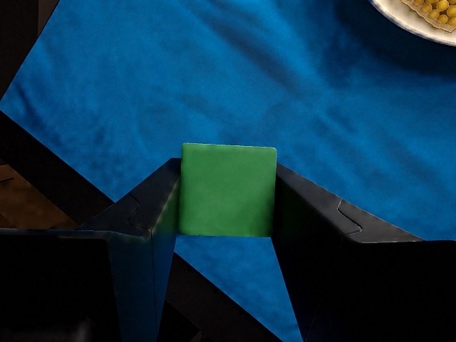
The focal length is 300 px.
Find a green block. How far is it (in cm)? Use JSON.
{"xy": [234, 187], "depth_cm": 9.1}
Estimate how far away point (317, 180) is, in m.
0.242
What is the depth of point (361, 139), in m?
0.235
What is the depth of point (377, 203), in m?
0.237
